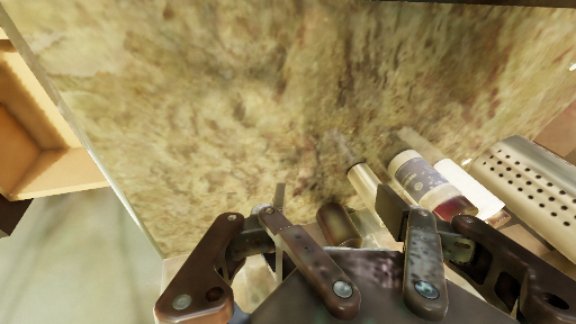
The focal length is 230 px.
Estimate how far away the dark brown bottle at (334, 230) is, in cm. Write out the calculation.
Actual size: about 4.6 cm
Edges: (324, 237), (351, 221)
Size in pixels = sqrt((351 - 324)^2 + (237 - 221)^2) = 31 px
Depth = focal length * actual size / size in pixels = 230 * 4.6 / 31 = 34.1 cm
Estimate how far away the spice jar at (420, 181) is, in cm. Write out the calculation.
Actual size: about 8.0 cm
Edges: (393, 157), (443, 201)
Size in pixels = sqrt((443 - 393)^2 + (201 - 157)^2) = 67 px
Depth = focal length * actual size / size in pixels = 230 * 8.0 / 67 = 27.5 cm
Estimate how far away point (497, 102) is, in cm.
30.2
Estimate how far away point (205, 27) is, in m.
0.151
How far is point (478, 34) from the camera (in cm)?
22.0
